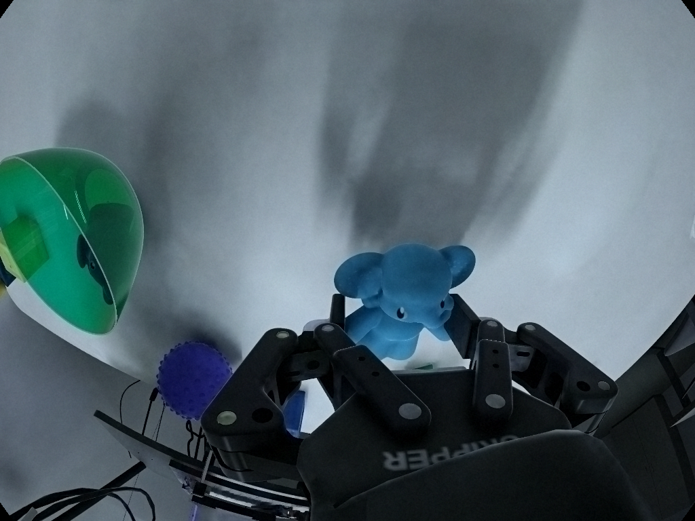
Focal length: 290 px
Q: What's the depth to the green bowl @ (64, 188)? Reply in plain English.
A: Around 9.9 centimetres.
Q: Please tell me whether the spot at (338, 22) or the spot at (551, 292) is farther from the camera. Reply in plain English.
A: The spot at (551, 292), I'd say.
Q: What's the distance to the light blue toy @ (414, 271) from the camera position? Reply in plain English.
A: Maybe 13.2 centimetres.
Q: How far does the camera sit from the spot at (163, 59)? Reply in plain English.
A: The spot at (163, 59) sits about 12.7 centimetres away.
